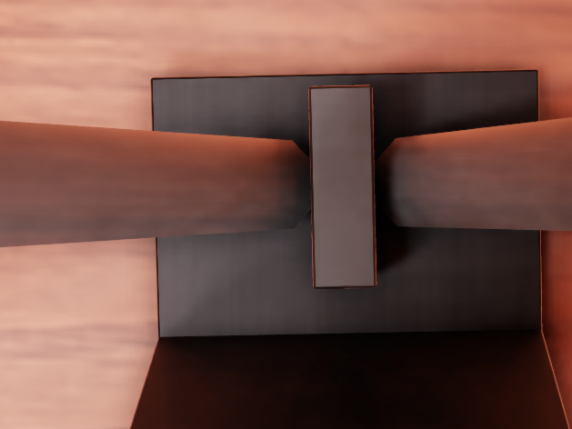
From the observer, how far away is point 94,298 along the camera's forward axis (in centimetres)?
13.8

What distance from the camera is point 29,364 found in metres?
0.138

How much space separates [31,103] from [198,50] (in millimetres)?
20

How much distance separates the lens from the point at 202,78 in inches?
5.18

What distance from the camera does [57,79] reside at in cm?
13.8

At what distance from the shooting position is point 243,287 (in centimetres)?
13.2

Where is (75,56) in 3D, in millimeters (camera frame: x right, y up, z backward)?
(-24, 18, -137)

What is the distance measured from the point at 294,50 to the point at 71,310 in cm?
3.9

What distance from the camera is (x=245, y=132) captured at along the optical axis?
131 millimetres

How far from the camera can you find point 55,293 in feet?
0.453

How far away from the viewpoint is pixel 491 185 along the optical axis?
0.330 feet

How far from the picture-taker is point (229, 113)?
13.1cm

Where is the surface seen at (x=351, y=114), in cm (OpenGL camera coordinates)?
(0.6, 0.9, -11.3)

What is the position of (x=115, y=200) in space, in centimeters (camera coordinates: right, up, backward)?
(-1.3, 0.1, -9.4)

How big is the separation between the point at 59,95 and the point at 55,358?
1.17 inches

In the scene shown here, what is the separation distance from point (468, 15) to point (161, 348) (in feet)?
0.164

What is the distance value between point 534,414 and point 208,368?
0.112 ft

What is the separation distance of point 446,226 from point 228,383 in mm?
28
